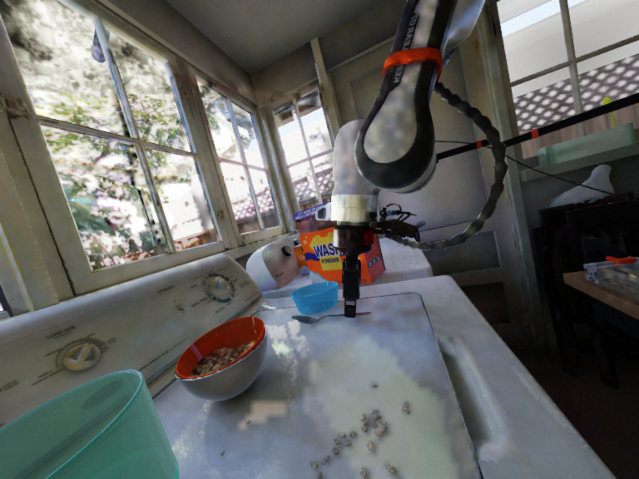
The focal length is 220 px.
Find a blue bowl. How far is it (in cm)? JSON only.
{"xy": [319, 300], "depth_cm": 48.2}
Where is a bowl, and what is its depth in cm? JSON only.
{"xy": [236, 380], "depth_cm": 26.4}
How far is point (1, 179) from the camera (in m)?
0.460
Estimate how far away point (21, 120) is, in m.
0.533
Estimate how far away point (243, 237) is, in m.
1.202
